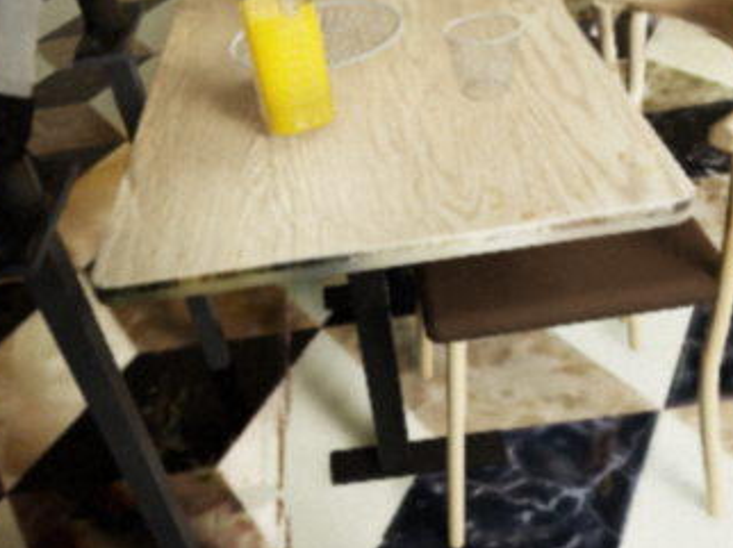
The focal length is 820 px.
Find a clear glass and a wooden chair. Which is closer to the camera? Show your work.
Clear glass: at (476, 62), depth: about 93.1 cm
Wooden chair: at (668, 276), depth: about 106.1 cm
Depths: 93.1 < 106.1
Closer: clear glass
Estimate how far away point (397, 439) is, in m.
1.428
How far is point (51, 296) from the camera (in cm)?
95.4
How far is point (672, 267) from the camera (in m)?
1.074
